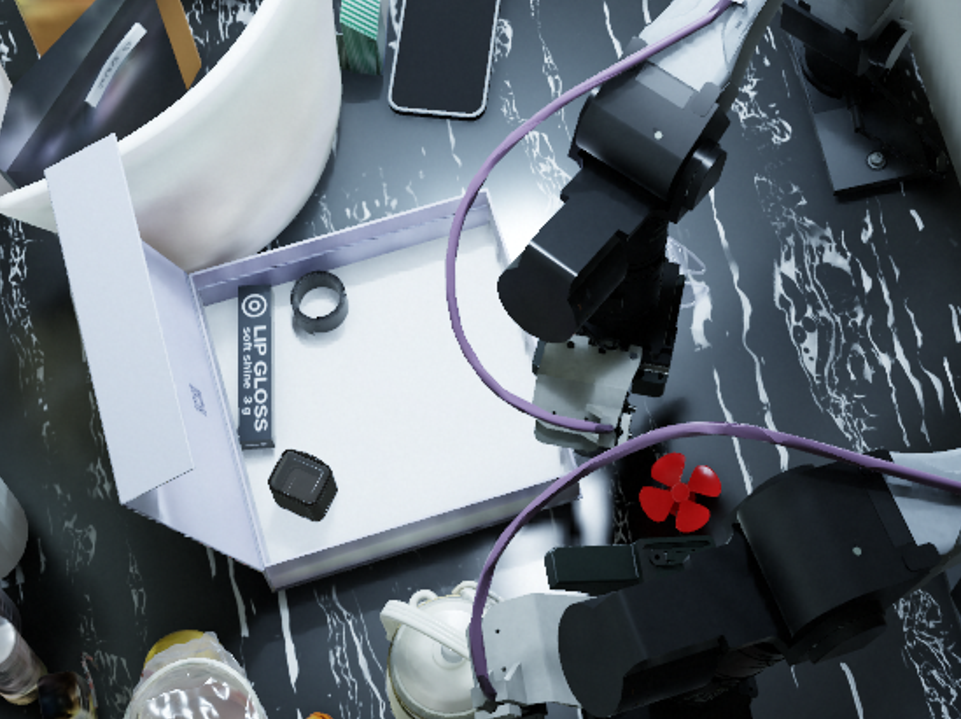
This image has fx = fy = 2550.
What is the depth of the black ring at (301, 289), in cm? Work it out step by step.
True size: about 4.4 cm
Edges: (309, 272), (329, 330)
Apparent size = sqrt((329 - 309)^2 + (330 - 272)^2) = 61 px
Distance = focal length * true size / apparent size = 2550 * 4.4 / 61 = 183.9 cm
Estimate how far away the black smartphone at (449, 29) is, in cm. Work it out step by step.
True size: about 7.5 cm
Edges: (399, 23), (495, 36)
Apparent size = sqrt((495 - 399)^2 + (36 - 23)^2) = 97 px
Distance = focal length * true size / apparent size = 2550 * 7.5 / 97 = 197.2 cm
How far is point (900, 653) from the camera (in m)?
1.761
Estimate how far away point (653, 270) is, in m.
1.592
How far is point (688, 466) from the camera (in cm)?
182.0
